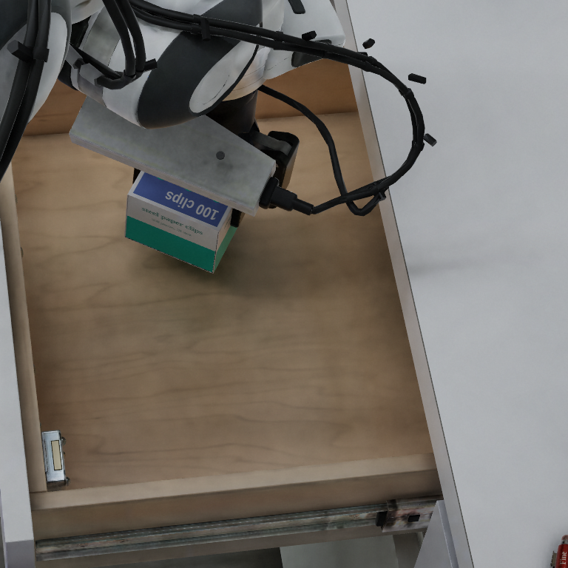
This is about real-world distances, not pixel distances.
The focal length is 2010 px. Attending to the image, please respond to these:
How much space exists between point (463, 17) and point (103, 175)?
1.021ft

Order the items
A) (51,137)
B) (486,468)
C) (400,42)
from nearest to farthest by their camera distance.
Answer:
(486,468) < (400,42) < (51,137)

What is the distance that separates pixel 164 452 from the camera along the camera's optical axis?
1.458 meters

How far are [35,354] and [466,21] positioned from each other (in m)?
0.405

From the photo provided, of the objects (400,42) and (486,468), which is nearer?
(486,468)

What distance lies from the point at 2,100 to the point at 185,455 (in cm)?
68.1

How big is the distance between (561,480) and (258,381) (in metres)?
0.286

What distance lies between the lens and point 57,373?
58.48 inches

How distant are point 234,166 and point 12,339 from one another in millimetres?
206

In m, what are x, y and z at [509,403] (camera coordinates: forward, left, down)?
(1.324, -0.149, 0.079)

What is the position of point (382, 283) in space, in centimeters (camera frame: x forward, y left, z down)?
(155.2, -7.6, 0.0)

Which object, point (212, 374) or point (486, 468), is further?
point (212, 374)

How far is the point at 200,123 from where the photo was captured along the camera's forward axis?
1315mm

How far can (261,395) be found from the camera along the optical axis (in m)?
1.490

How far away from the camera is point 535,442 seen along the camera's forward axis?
1.310 m

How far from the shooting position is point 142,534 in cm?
138.2

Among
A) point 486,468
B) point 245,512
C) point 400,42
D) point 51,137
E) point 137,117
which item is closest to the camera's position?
point 137,117

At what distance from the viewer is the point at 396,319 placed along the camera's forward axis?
5.039 feet

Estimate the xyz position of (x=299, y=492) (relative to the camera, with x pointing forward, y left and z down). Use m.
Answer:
(1.376, -0.010, 0.143)

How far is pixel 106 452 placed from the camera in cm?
145.4

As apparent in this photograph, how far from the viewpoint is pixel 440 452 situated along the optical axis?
4.341 ft

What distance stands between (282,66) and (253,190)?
0.309ft
